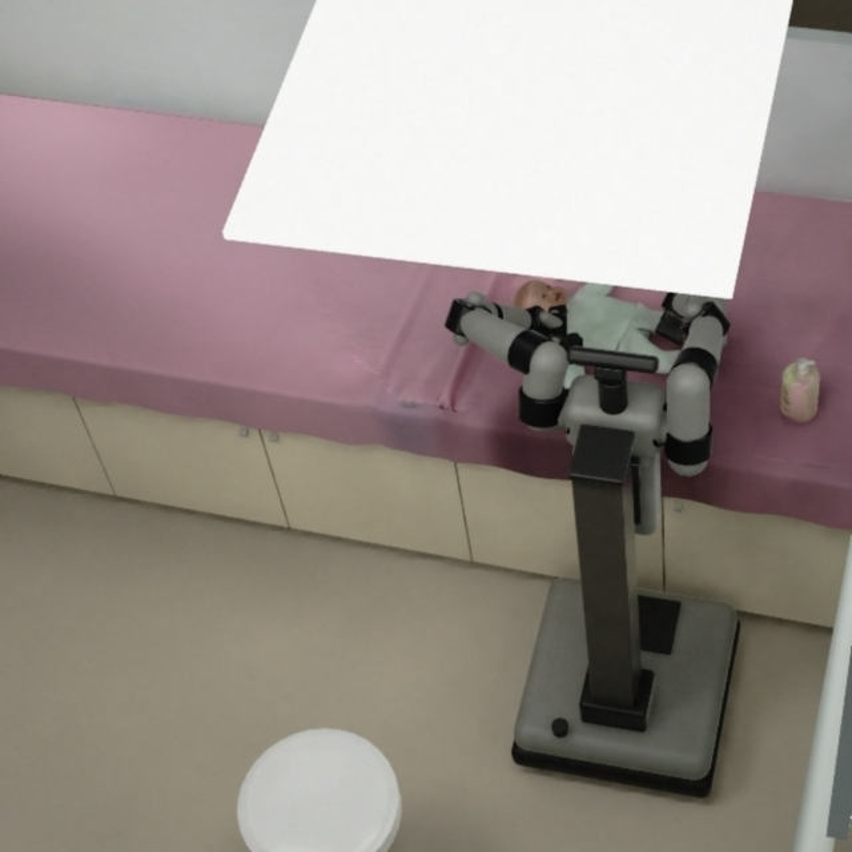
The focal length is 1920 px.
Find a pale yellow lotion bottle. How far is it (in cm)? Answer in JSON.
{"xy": [798, 384], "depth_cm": 424.0}
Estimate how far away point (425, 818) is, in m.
4.677
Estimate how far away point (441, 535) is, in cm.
493.2
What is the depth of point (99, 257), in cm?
488.2
